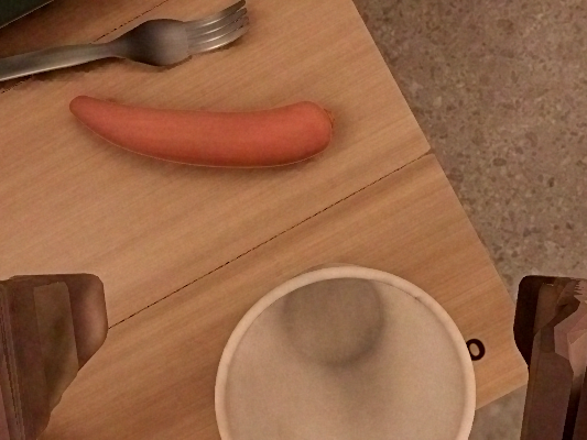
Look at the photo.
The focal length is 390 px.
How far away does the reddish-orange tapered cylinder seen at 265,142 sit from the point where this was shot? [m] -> 0.202 meters
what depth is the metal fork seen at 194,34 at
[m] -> 0.230 meters
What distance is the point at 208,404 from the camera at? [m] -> 0.238 meters
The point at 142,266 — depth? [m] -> 0.238 meters
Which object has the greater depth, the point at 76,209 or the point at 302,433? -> the point at 76,209
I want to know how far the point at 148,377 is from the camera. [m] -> 0.240 meters
